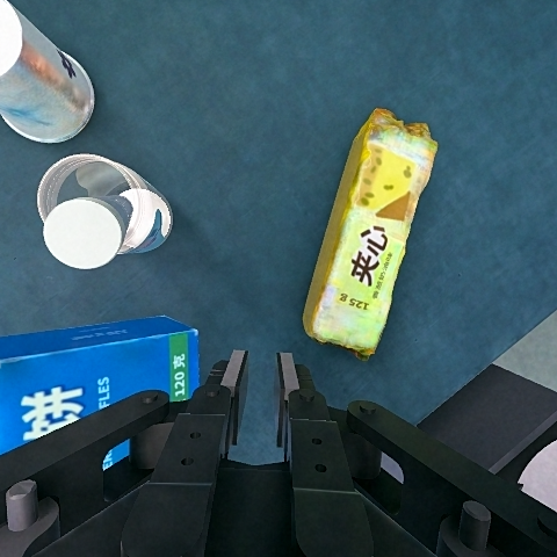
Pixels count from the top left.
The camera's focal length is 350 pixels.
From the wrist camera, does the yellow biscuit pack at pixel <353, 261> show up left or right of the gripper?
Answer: From what I can see, right.
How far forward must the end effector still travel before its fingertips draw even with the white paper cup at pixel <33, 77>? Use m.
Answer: Approximately 0.101 m.
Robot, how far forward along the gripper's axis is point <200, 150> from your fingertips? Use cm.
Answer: Close to 17.8 cm.
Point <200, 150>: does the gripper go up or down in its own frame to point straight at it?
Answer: It's up.
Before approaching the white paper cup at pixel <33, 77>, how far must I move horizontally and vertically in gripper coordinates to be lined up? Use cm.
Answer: You'd move 14.8 cm left and 15.8 cm up.
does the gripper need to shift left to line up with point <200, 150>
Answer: Yes
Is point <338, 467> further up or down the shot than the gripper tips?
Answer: Point <338, 467> is further down in the shot.
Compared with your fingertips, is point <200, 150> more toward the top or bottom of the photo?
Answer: Point <200, 150> is closer to the top edge than the fingertips.
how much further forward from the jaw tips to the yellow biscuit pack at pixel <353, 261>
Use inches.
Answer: Around 5.2 in forward.
